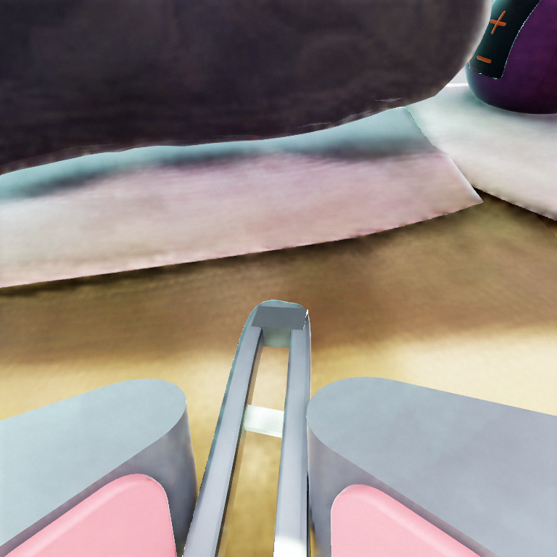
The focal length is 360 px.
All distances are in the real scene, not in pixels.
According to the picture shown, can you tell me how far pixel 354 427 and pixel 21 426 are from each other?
0.202ft

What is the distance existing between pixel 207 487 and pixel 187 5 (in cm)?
25.2

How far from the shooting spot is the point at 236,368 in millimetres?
99

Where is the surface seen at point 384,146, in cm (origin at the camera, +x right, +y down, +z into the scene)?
(8.4, -10.5, 28.6)

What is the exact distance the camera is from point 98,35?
21.3cm

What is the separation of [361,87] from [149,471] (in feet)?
0.882

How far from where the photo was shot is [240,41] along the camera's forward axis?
0.229 metres

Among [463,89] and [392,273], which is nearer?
[392,273]

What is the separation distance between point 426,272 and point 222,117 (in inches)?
7.12

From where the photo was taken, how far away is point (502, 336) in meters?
0.167

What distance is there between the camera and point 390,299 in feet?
0.609

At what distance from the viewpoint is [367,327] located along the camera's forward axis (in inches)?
6.85

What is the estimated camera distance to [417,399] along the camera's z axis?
6.9 centimetres

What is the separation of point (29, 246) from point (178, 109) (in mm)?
133

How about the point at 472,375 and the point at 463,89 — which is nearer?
the point at 472,375

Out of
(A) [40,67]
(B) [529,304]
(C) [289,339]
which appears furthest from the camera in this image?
(A) [40,67]

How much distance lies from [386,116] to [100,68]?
24.1cm

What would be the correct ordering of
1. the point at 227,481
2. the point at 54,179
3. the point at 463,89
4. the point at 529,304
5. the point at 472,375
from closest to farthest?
1. the point at 227,481
2. the point at 472,375
3. the point at 529,304
4. the point at 54,179
5. the point at 463,89

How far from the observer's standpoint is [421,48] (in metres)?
0.242

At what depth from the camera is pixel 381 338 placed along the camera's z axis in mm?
169

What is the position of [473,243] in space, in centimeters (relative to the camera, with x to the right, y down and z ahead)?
(11.5, -2.1, 21.3)

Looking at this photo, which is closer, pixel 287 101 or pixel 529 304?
pixel 529 304

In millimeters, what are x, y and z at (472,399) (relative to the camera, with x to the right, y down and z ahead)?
(37, 23, 69)
